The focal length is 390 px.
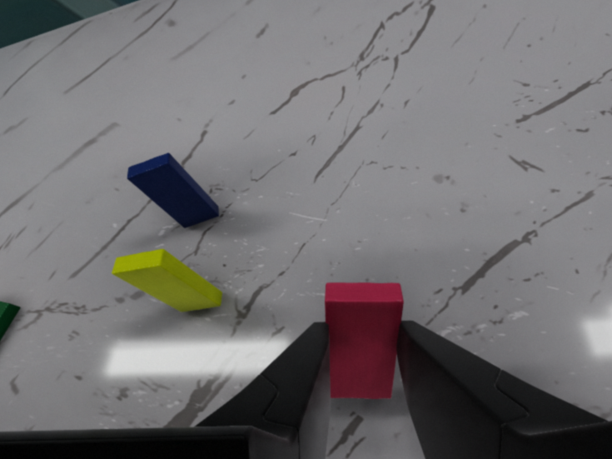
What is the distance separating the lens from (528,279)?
5.40 inches

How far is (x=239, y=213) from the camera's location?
7.71 inches

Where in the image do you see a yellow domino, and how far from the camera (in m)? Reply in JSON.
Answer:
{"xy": [171, 276], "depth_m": 0.145}

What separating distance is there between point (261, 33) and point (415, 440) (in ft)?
0.867

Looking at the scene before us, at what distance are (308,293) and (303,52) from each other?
0.165 m

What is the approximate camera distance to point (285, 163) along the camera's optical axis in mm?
203

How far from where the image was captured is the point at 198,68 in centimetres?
27.5

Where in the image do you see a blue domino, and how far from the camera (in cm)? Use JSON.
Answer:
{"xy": [166, 182], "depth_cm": 17.1}

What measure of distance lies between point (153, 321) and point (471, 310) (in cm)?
13.5

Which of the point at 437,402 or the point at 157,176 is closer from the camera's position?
the point at 437,402

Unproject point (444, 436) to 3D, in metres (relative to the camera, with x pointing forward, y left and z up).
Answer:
(0.074, -0.026, -0.038)

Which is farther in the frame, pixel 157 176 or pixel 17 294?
pixel 17 294

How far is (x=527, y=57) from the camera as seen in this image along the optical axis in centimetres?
18.7

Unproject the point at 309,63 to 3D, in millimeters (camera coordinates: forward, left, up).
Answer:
(240, -2, 105)

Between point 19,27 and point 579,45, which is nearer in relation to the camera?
point 579,45

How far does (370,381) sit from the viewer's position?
0.117 m

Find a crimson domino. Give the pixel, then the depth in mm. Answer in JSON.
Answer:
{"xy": [367, 357], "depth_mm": 110}

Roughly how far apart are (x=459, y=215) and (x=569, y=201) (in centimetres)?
4.2

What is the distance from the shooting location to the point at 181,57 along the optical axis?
0.290 meters

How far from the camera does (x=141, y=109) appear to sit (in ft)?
0.888
